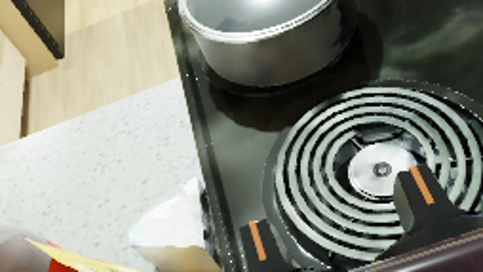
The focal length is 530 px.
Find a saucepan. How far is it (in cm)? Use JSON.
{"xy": [295, 54], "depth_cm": 53.4}
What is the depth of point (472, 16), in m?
0.571
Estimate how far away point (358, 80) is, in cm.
56.7
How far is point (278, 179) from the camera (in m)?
0.506
